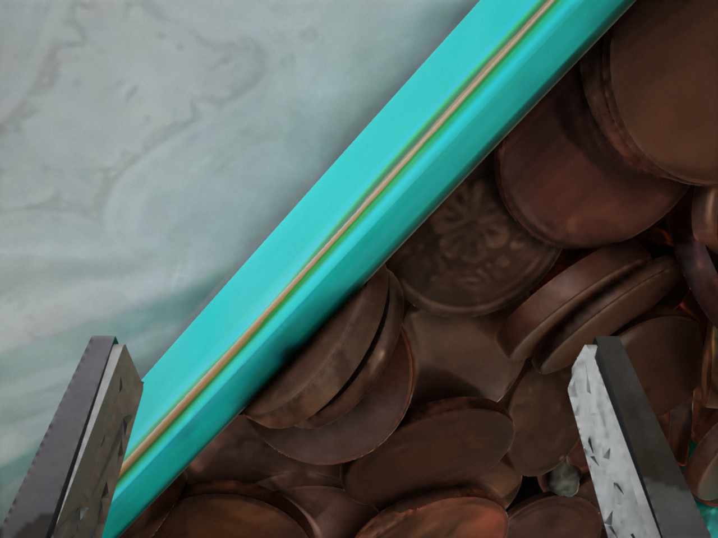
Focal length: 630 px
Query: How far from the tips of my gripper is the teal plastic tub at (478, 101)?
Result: 9.9 centimeters
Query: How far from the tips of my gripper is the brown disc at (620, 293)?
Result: 16.6 centimeters
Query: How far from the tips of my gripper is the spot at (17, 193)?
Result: 20.7 centimeters
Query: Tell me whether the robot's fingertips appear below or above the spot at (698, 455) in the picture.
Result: above
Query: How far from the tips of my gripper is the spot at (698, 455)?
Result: 29.5 centimeters
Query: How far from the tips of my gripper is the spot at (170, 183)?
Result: 18.3 centimeters
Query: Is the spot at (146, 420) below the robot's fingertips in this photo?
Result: yes
